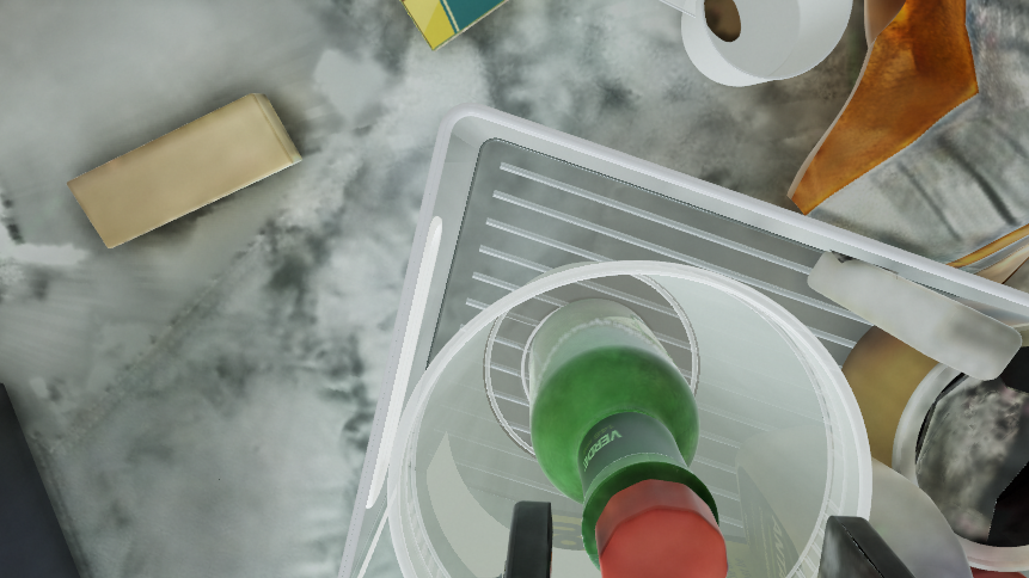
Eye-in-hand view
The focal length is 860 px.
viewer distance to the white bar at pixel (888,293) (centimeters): 27
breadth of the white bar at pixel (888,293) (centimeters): 2
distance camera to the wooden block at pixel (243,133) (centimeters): 30
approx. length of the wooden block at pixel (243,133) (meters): 0.08
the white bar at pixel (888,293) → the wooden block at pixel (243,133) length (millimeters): 222
